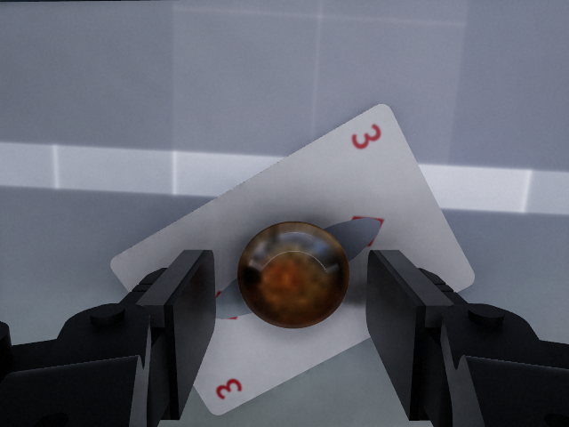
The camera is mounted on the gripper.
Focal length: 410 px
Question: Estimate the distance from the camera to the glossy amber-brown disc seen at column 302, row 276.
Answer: approximately 4.2 inches

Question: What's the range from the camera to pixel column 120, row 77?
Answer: approximately 4.2 inches

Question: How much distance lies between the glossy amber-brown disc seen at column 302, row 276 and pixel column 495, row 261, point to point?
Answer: approximately 2.2 inches

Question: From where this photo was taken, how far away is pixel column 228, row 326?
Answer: approximately 4.8 inches

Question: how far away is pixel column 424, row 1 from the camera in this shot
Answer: approximately 4.1 inches

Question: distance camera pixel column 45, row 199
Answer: approximately 4.5 inches

